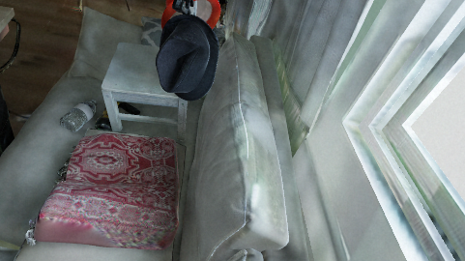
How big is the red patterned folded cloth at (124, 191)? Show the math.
Physical size ≈ 34.3 cm
Edges: (53, 189), (178, 193)
Size in the image = sqrt((178 - 53)^2 + (193 - 189)^2) = 125 px
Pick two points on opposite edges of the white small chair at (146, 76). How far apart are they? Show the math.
Physical size ≈ 30.1 cm
Edges: (141, 121), (151, 46)
Size in the image = sqrt((151 - 141)^2 + (121 - 46)^2) = 76 px
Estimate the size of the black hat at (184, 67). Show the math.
Physical size ≈ 26.2 cm
Edges: (178, 96), (197, 16)
Size in the image = sqrt((197 - 178)^2 + (96 - 16)^2) = 82 px
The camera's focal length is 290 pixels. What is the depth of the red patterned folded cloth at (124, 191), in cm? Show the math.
Distance from the camera = focal length * physical size / size in the image = 290 * 34.3 / 125 = 79.6 cm
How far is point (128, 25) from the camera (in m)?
1.38
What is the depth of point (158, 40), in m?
1.31
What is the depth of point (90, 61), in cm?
134.0
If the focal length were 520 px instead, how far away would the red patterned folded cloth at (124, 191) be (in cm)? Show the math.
Distance from the camera = focal length * physical size / size in the image = 520 * 34.3 / 125 = 142.7 cm
